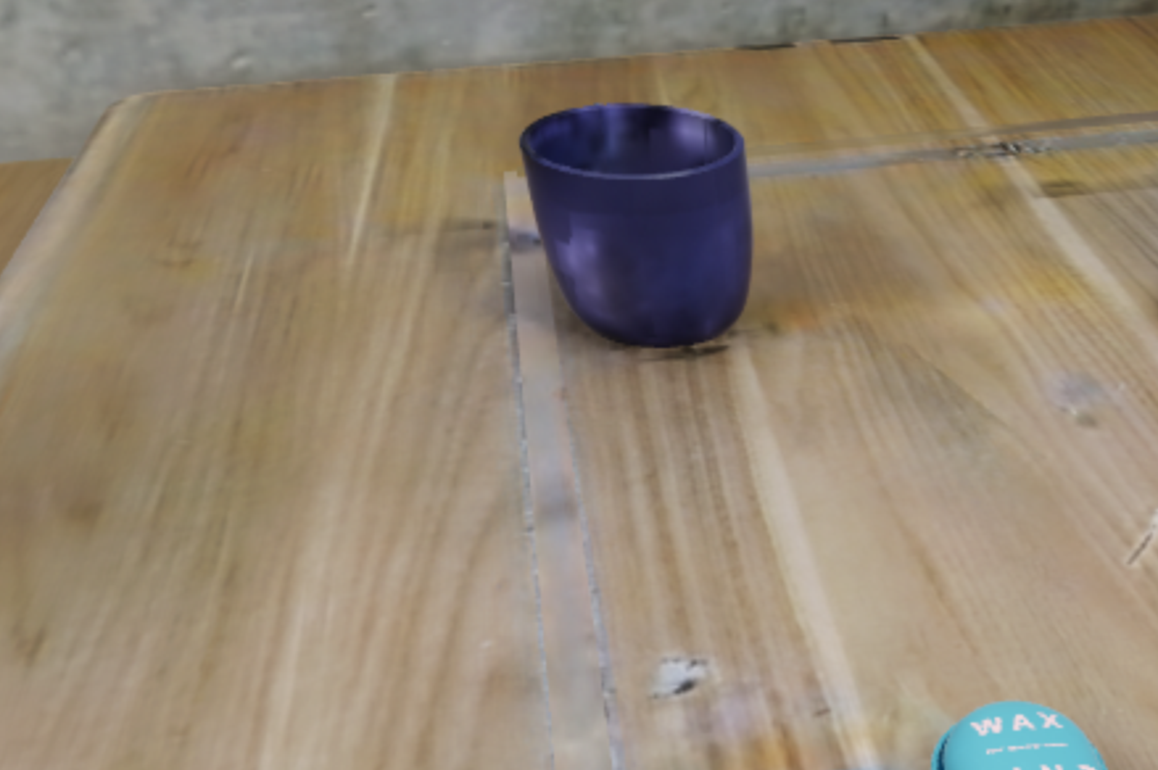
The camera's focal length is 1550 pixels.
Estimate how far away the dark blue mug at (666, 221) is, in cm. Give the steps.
Physical size ~ 9.0 cm
Endpoints: (541, 237), (751, 211)
Size in pixels = sqrt((751 - 541)**2 + (237 - 211)**2) = 212 px
Distance = focal length * physical size / size in pixels = 1550 * 9.0 / 212 = 65.8 cm
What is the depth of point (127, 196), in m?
0.843
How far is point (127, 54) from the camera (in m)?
0.995
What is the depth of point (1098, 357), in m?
0.647
